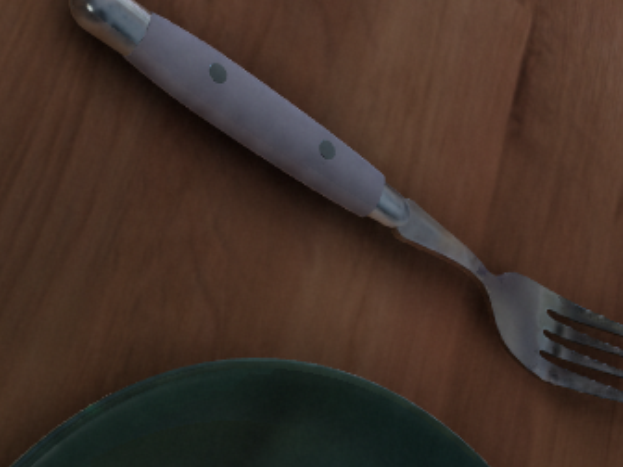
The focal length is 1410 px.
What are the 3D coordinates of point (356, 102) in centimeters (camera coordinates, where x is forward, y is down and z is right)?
(37.7, -3.5, 1.2)

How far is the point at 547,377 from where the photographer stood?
1.283 ft

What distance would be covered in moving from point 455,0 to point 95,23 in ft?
0.44

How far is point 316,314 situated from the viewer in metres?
0.35

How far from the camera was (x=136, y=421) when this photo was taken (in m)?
0.28

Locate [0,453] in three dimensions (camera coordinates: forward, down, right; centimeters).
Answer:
(28.3, 4.4, -6.1)

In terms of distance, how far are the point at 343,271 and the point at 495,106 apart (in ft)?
0.29

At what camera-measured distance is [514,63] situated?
0.43 m

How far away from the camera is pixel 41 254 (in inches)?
11.87

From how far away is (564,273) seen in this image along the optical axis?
0.41 meters

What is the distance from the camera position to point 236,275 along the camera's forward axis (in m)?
0.33

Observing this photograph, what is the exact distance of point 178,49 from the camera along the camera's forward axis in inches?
12.92

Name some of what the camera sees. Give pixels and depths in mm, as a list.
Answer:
- fork (101, 6): 319 mm
